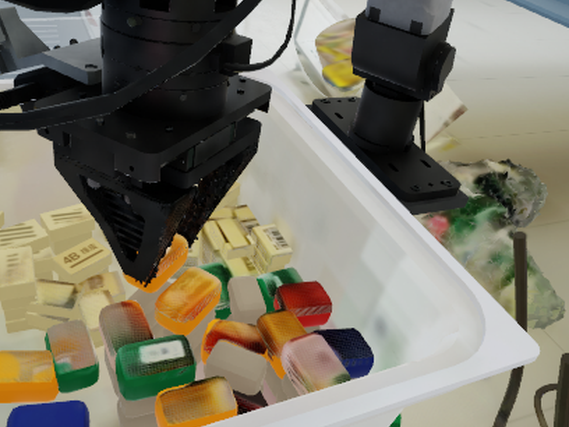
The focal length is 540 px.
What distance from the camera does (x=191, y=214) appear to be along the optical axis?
11.94 inches

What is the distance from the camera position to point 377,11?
1.541 feet

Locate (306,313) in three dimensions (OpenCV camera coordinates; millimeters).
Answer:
(13, 58, 318)

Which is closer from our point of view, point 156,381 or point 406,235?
point 156,381

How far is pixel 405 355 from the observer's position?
10.64 inches

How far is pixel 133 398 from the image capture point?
10.02 inches

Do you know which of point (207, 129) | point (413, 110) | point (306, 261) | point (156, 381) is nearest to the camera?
point (207, 129)

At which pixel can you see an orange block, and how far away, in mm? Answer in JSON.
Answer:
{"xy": [177, 297], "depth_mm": 285}

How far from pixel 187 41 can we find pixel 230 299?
0.17 m

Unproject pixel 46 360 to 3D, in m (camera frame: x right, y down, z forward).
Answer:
(-0.126, 0.078, 0.282)

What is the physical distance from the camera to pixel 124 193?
0.23 m

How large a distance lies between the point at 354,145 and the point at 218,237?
250 millimetres

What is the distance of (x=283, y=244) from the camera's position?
1.194ft

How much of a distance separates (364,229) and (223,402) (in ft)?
0.38

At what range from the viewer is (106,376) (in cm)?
30.5

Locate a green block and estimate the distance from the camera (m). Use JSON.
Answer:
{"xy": [137, 369], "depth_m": 0.251}

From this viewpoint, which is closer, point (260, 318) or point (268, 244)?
point (260, 318)

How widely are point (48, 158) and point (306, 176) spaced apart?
0.580 feet

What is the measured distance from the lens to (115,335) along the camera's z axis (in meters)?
0.27
